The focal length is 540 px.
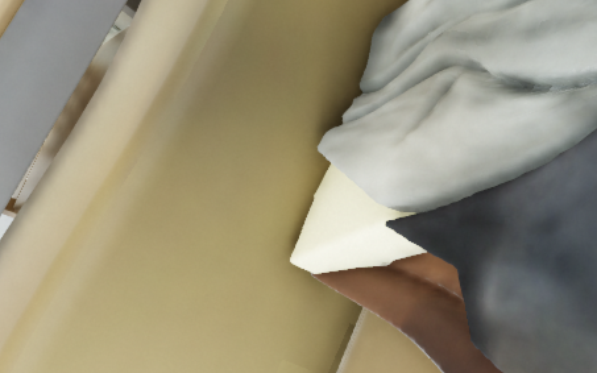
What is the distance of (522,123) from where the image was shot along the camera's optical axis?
290 millimetres

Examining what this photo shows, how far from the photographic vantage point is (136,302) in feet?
1.20

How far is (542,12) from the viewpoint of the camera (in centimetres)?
30.4

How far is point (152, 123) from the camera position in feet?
1.21

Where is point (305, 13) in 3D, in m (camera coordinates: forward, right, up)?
(0.409, 0.006, 0.126)

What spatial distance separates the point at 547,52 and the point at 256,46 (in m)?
0.19

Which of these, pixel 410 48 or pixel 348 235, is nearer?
pixel 348 235

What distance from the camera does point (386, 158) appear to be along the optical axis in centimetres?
34.7

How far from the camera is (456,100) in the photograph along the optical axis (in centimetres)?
33.7

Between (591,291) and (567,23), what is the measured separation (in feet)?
0.49

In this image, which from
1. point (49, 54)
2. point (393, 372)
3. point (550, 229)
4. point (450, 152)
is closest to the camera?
point (550, 229)

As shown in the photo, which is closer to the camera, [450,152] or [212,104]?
[450,152]

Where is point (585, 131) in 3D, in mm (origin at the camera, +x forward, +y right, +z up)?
(259, 141, 27)

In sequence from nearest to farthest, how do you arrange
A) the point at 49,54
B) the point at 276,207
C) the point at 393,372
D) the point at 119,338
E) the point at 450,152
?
the point at 450,152 < the point at 119,338 < the point at 393,372 < the point at 276,207 < the point at 49,54

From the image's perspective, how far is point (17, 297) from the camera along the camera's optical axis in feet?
1.20

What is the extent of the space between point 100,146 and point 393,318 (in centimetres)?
24.1

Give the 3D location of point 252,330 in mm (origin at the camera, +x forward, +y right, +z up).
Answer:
(416, -35, -111)

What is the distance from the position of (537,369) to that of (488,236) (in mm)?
70

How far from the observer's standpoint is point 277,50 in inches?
15.72

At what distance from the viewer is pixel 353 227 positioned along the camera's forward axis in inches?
14.84

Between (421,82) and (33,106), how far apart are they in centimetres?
30.0

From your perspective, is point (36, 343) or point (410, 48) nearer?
point (36, 343)

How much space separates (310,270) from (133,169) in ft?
0.50
